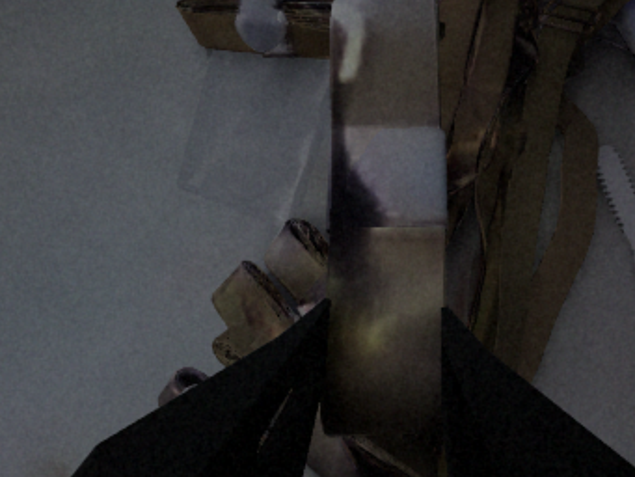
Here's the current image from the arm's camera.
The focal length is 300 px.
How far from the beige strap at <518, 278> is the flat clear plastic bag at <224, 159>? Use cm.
About 33.6 cm.
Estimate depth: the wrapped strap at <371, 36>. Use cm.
About 12.4 cm.
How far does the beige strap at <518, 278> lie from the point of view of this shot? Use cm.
About 26.2 cm.
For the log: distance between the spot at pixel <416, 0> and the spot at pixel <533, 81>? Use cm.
About 26.0 cm.
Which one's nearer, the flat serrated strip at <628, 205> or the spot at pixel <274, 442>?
The spot at pixel <274, 442>.
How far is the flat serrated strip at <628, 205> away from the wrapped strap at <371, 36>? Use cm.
About 34.1 cm.
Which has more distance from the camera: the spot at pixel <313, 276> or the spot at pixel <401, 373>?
The spot at pixel <313, 276>.
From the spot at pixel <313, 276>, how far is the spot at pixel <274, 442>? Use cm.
About 17.9 cm.
